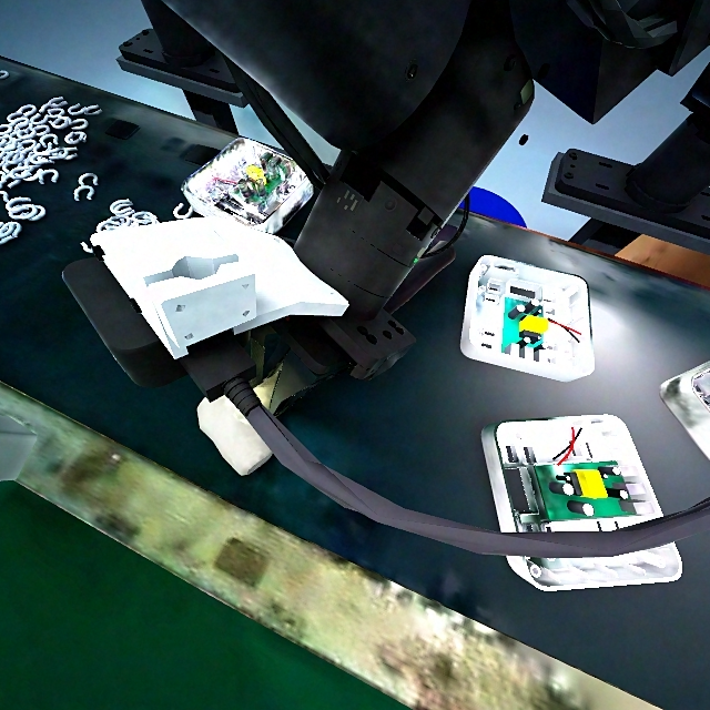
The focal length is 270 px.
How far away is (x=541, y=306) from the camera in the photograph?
23.9cm

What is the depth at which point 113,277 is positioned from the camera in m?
0.08

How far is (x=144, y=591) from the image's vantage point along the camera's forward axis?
0.17 metres

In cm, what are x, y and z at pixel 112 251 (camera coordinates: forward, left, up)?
(8.0, 7.3, 3.1)

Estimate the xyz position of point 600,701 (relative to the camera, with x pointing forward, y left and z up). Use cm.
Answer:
(15.2, -14.0, -19.8)

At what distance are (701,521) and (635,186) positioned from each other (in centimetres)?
37.0

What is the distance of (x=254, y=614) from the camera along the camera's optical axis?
0.16 metres

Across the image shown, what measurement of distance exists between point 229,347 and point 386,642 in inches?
7.79

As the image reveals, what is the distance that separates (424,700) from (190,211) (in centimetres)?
42.5

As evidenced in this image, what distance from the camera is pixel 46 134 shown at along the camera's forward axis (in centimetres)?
31.8

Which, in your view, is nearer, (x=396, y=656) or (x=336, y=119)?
(x=336, y=119)

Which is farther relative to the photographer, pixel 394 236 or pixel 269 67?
pixel 394 236

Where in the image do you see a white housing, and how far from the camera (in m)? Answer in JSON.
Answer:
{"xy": [595, 490], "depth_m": 0.173}

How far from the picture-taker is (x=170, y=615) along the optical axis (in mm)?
164

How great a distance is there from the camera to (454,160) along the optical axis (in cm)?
9.7

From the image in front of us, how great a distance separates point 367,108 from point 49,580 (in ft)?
1.00

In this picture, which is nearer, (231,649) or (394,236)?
(394,236)

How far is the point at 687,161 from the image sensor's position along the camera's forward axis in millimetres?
249
